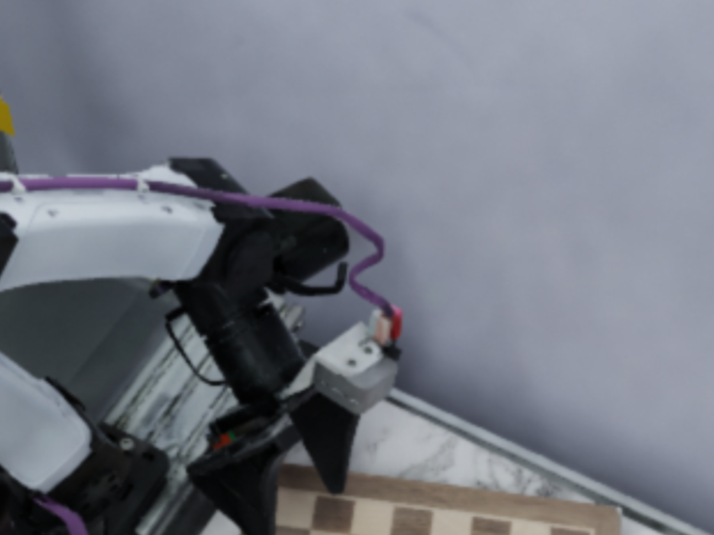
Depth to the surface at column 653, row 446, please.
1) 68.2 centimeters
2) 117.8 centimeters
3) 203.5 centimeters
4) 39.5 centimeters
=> 2) 117.8 centimeters
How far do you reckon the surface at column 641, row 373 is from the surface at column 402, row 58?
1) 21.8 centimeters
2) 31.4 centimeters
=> 2) 31.4 centimeters
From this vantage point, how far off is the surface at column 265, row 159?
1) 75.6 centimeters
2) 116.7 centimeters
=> 2) 116.7 centimeters
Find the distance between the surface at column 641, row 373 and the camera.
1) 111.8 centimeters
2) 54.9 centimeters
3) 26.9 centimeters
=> 1) 111.8 centimeters
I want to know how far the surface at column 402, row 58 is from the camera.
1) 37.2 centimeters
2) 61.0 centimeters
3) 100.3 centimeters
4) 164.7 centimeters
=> 3) 100.3 centimeters
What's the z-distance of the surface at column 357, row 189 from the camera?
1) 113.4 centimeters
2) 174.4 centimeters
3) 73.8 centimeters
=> 1) 113.4 centimeters
